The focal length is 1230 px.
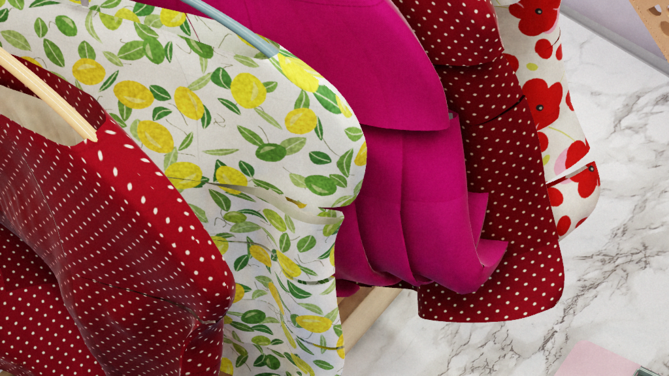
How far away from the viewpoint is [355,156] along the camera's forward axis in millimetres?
871

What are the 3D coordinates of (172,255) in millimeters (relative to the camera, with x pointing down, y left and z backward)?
(42, 100, -759)

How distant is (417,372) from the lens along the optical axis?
3.921ft

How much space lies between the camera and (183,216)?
758 millimetres

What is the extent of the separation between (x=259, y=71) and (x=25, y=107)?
0.543ft

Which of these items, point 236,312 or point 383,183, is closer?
point 383,183

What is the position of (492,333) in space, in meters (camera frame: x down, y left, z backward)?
(0.145, -0.157, -1.224)

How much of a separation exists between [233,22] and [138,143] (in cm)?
14.2

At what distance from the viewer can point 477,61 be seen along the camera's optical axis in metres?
0.89

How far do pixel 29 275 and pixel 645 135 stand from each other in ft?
2.38

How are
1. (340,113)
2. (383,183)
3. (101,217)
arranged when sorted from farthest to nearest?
(383,183), (340,113), (101,217)

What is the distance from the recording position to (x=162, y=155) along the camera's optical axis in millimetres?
929

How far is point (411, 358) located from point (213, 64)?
1.491 ft

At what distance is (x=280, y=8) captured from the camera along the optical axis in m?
0.89

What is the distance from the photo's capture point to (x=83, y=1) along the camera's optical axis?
2.917ft

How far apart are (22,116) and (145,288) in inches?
6.14

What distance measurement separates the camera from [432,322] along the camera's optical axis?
4.062ft

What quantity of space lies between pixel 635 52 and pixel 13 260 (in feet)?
2.77

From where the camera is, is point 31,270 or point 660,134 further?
point 660,134

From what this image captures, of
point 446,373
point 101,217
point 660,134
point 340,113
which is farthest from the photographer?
point 660,134

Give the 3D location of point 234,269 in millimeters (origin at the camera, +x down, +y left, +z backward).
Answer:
(66, 81, -1002)

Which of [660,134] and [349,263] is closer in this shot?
[349,263]

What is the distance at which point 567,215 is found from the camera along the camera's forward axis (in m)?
1.03
